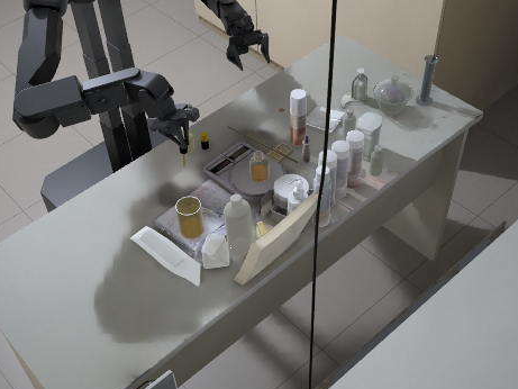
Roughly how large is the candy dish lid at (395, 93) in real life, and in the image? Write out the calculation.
Physical size ~ 9.3 cm
Edges: (382, 81), (403, 101)
Apparent size = sqrt((403 - 382)**2 + (101 - 81)**2) = 29 px
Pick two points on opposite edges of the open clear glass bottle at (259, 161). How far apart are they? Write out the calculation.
Physical size ~ 8.9 cm
Edges: (259, 150), (259, 181)
Apparent size = 181 - 150 = 31 px
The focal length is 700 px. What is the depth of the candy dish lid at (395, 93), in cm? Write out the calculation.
Distance from the camera = focal length * physical size / apparent size = 700 * 9.3 / 29 = 224.5 cm
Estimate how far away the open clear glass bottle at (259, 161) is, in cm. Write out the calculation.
Distance from the camera = focal length * physical size / apparent size = 700 * 8.9 / 31 = 201.0 cm
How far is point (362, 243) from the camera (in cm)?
280.5
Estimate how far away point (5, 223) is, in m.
3.007
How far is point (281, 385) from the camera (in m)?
2.418
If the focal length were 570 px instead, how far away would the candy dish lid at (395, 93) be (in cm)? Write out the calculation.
Distance from the camera = focal length * physical size / apparent size = 570 * 9.3 / 29 = 182.8 cm
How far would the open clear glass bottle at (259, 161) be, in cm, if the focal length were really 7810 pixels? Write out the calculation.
Distance from the camera = focal length * physical size / apparent size = 7810 * 8.9 / 31 = 2242.2 cm
